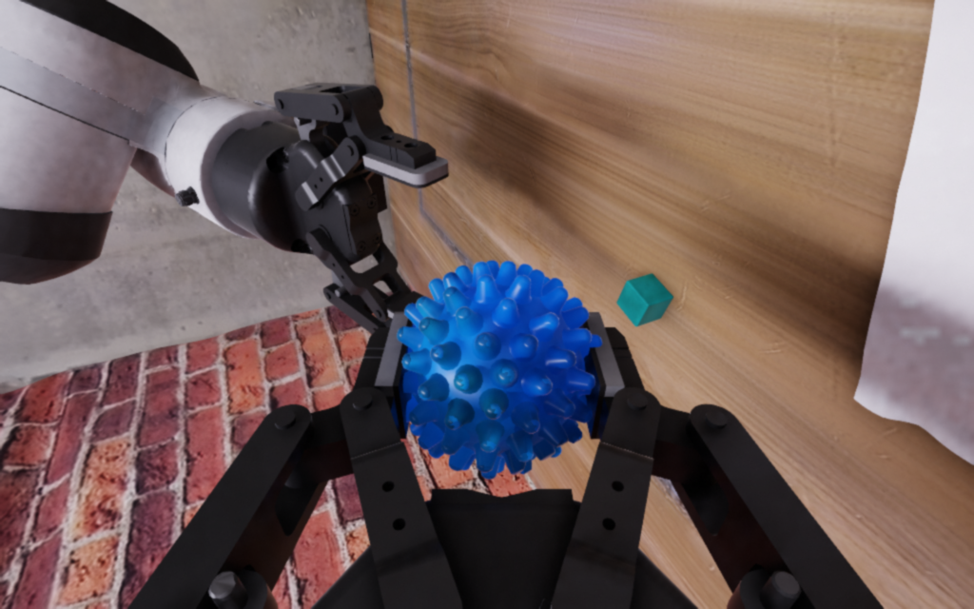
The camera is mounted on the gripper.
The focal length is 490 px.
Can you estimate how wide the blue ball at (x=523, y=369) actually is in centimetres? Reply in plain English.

To grasp the blue ball at (x=523, y=369), the gripper must open about 5.3cm.

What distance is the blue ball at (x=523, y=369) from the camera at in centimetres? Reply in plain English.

Looking through the camera, the blue ball at (x=523, y=369) is about 13.0cm away.

